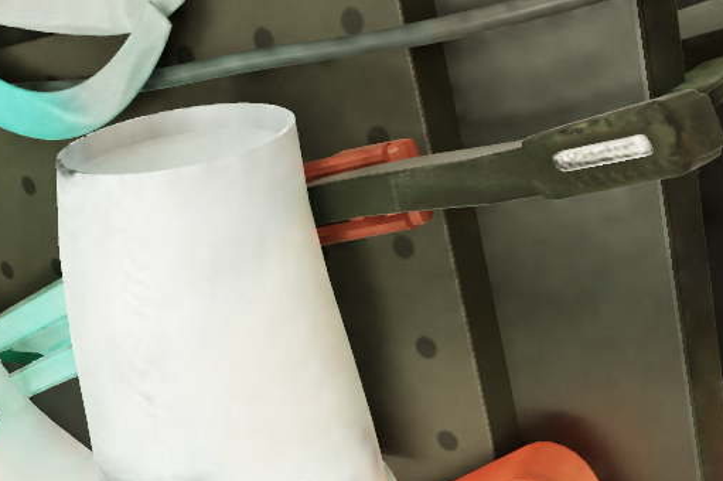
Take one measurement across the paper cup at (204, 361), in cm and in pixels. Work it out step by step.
Physical span: about 5.8 cm
Edge pixels: (79, 376), (349, 344)
Span in pixels = sqrt((349 - 79)^2 + (376 - 344)^2) = 272 px
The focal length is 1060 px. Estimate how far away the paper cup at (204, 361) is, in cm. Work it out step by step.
Depth = focal length * physical span / span in pixels = 1060 * 5.8 / 272 = 22.6 cm
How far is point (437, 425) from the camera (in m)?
0.266
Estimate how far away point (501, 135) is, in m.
0.235
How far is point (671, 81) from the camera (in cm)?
22.0
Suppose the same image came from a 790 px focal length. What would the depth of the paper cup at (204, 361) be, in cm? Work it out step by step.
Depth = focal length * physical span / span in pixels = 790 * 5.8 / 272 = 16.8 cm
